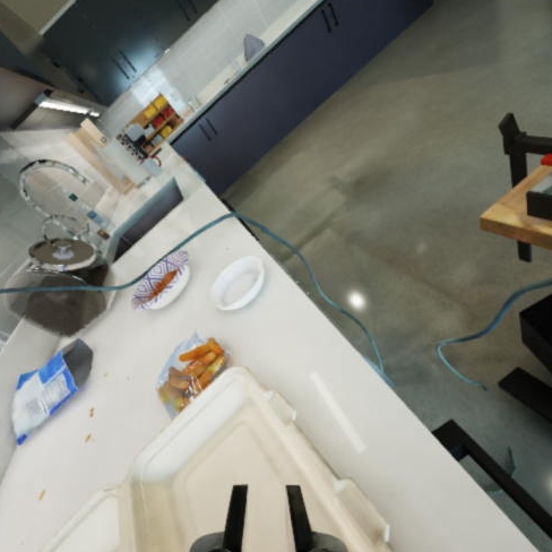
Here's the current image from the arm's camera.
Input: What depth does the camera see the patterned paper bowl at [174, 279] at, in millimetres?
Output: Approximately 487 millimetres.
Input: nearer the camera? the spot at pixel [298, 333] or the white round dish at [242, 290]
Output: The spot at pixel [298, 333] is closer to the camera.
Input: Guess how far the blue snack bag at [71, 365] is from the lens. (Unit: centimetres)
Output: About 56.8 centimetres.
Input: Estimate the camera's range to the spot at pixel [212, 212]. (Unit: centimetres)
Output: The depth is 72.1 centimetres.
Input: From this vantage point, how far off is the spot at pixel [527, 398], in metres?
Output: Maybe 0.770 metres.
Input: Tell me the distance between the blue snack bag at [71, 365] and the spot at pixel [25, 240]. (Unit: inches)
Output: About 26.5 inches.
